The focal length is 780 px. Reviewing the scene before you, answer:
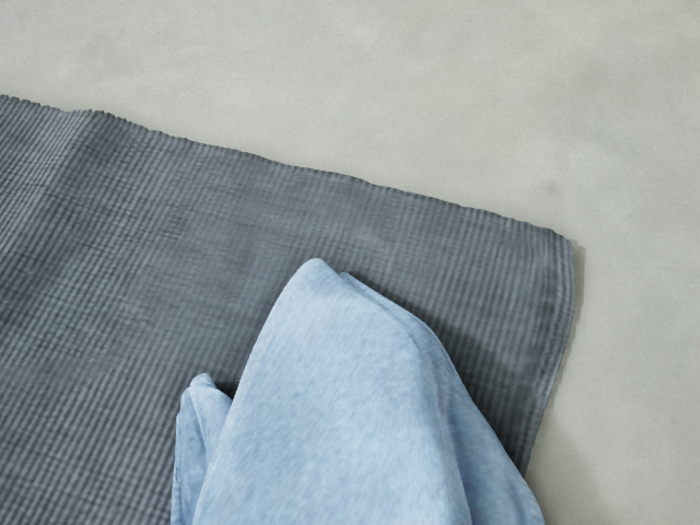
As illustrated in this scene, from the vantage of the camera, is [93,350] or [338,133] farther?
[338,133]

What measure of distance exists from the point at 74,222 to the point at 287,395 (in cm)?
12.8

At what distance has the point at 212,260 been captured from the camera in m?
0.301

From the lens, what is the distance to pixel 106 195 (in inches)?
12.57

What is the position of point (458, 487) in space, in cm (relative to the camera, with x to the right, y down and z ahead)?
(3.0, 6.1, 21.0)

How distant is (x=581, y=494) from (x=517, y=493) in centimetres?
2.5

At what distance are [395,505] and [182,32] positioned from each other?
25.8cm

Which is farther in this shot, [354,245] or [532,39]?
[532,39]

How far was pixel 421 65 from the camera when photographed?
35.6 cm

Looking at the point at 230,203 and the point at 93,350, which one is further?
the point at 230,203

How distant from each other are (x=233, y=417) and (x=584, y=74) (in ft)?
0.732

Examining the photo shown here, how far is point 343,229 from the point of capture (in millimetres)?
306

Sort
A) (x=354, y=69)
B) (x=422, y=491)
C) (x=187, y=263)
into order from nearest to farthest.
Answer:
1. (x=422, y=491)
2. (x=187, y=263)
3. (x=354, y=69)

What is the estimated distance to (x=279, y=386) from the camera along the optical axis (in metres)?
0.244

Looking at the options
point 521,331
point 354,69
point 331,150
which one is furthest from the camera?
point 354,69

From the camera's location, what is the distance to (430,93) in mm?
346

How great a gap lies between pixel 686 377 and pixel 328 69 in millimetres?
201

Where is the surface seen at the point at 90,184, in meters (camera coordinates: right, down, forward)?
(-0.106, -0.032, 0.321)

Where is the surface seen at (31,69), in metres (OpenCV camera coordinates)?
(-0.148, -0.090, 0.365)

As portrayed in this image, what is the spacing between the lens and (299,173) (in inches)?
12.64

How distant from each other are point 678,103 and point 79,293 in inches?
10.33

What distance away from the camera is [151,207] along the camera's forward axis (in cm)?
31.6

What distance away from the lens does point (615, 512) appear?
24.6cm
